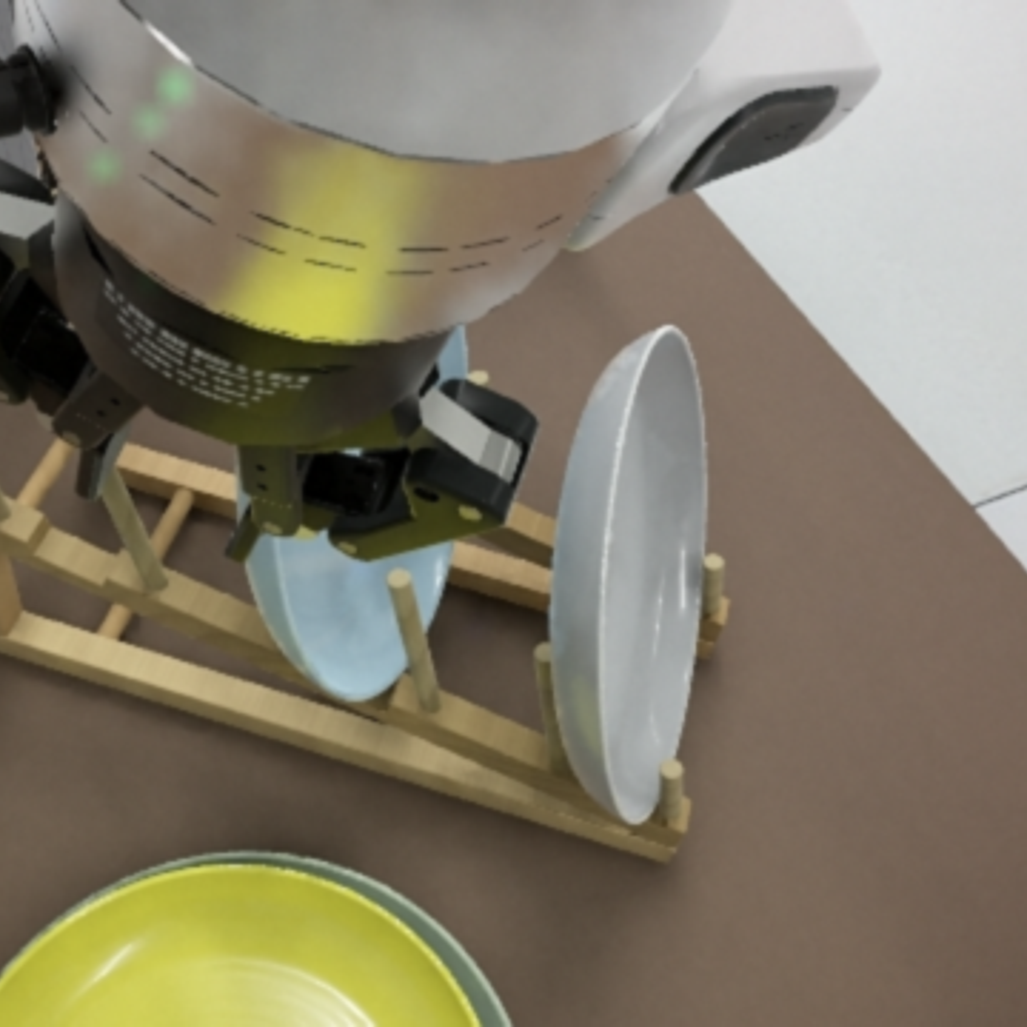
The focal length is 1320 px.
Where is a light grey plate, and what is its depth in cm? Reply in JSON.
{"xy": [626, 594], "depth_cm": 52.5}
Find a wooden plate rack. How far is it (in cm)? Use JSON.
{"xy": [474, 740], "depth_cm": 49.8}
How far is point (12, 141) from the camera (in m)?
0.65
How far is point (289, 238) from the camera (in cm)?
16.0
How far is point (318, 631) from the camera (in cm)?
48.3
